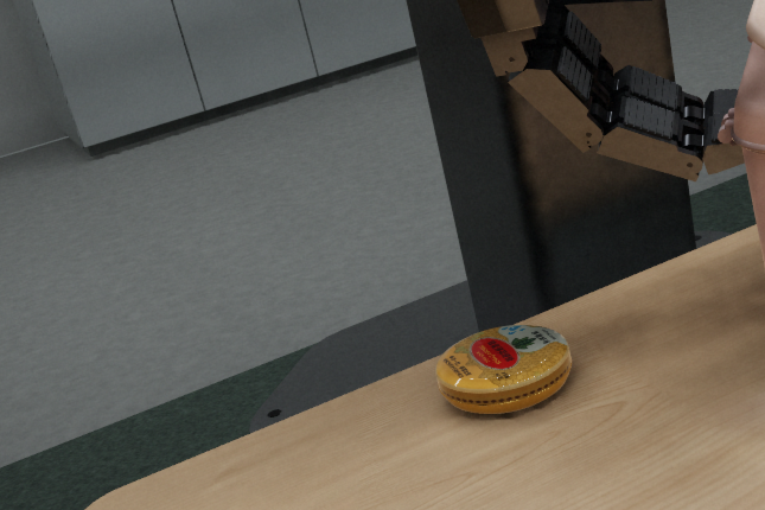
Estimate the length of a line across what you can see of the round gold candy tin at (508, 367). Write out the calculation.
True size ≈ 7.0 cm
Opposite edges: (437, 382), (570, 356)
Size in the image = √((570 − 437)² + (382 − 356)²) = 136 px
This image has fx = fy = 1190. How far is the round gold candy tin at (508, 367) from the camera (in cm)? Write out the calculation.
Depth = focal length × true size / size in the image = 1190 × 7.0 / 136 = 61.2 cm
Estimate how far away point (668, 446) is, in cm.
55.6
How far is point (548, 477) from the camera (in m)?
0.551
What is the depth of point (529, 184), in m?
0.810
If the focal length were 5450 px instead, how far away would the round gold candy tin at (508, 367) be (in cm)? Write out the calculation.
Depth = focal length × true size / size in the image = 5450 × 7.0 / 136 = 280.5 cm
